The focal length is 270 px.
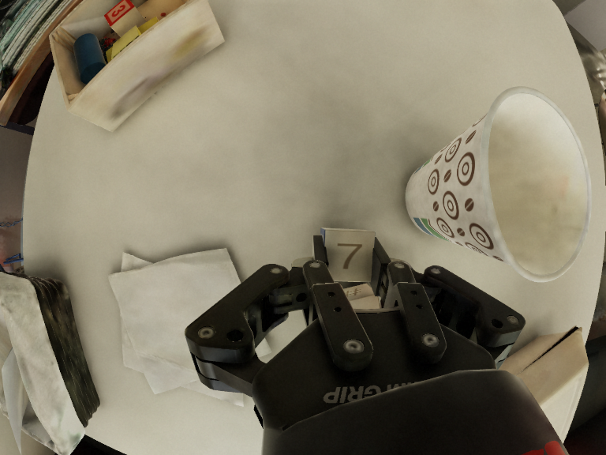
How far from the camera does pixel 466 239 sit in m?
0.117

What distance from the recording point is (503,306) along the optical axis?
0.089 m

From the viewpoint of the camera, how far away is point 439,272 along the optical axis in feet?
0.391

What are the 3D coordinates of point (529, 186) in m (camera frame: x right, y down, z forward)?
(0.145, -0.027, 0.126)

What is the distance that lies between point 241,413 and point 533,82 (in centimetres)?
46.7

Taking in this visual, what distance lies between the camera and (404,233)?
0.637ft

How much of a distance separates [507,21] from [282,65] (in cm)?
30.2

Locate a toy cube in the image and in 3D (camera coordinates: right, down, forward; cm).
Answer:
(357,260), at (3.2, 1.9, 15.2)

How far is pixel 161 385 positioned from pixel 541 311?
397 mm

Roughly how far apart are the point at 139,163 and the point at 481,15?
398 millimetres

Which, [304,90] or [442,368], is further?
[304,90]

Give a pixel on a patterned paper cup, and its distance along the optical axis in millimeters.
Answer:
(500, 178), 150 millimeters

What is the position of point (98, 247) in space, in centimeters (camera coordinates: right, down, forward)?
(-18.6, 1.8, 19.2)

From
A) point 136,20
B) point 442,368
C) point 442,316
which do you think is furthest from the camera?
point 136,20

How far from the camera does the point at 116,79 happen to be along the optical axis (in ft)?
0.468

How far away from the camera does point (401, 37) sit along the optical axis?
190mm

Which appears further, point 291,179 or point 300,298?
point 291,179

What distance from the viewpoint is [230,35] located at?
189mm

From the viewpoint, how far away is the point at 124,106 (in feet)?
0.569
